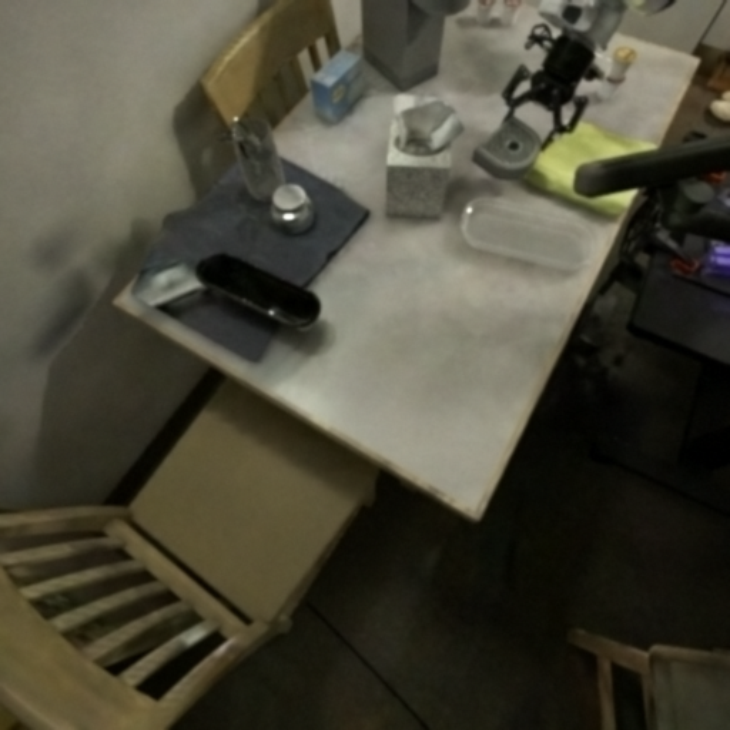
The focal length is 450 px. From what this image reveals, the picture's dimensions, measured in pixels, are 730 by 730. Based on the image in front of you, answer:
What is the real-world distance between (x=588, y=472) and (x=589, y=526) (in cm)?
16.5

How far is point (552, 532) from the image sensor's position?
4.466ft

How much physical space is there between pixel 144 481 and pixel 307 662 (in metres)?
0.74

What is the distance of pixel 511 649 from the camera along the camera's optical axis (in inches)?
49.03

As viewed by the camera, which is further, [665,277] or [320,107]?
[320,107]

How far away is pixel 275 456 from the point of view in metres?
1.02

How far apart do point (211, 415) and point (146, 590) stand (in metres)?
0.39

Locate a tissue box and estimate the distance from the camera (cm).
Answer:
(422,184), 81.4 cm

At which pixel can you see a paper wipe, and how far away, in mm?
[428,117], 790 mm

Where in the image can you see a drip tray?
(513, 173)

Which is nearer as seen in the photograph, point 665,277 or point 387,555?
point 665,277

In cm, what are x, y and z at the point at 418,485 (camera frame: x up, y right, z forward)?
(-18.6, 8.3, 69.3)

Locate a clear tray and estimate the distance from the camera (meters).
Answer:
(516, 237), 0.870 meters

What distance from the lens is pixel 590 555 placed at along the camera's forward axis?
4.374ft

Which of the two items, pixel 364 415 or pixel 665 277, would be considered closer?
pixel 364 415

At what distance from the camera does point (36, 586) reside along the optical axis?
0.64 metres

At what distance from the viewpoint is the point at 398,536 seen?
1369 mm

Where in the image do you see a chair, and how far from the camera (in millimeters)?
(291, 29), 1005 millimeters

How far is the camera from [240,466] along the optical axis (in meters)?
1.02

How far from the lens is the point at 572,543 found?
4.419 feet

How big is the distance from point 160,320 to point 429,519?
981 millimetres

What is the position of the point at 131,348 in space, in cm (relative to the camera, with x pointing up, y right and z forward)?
(4.2, -59.0, 113.6)
